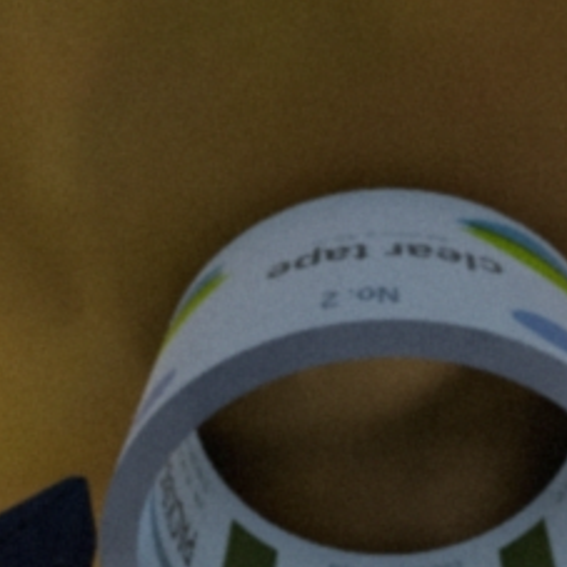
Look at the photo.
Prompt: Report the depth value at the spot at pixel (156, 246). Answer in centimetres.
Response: 18 centimetres.

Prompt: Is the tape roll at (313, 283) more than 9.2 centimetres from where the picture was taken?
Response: Yes.

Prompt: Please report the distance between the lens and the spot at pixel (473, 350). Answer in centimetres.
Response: 13 centimetres.

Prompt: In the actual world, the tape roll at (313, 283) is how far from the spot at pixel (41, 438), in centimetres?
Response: 8 centimetres.

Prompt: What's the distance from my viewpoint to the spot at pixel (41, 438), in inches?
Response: 8 inches.

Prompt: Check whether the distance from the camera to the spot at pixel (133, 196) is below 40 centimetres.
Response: Yes.

